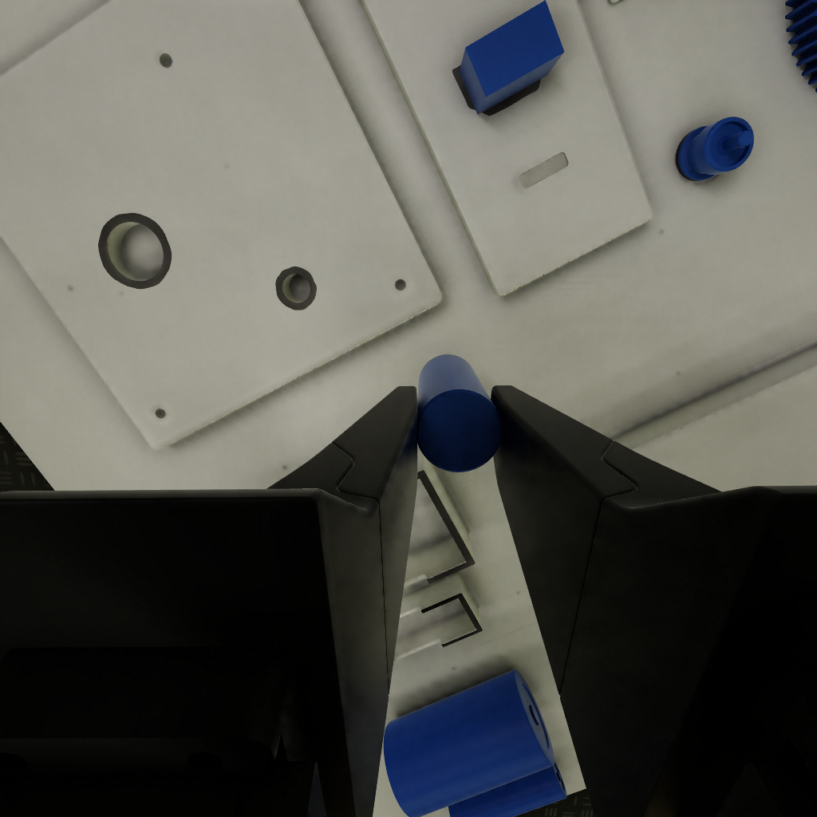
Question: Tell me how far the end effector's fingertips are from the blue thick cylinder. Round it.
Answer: 6 inches

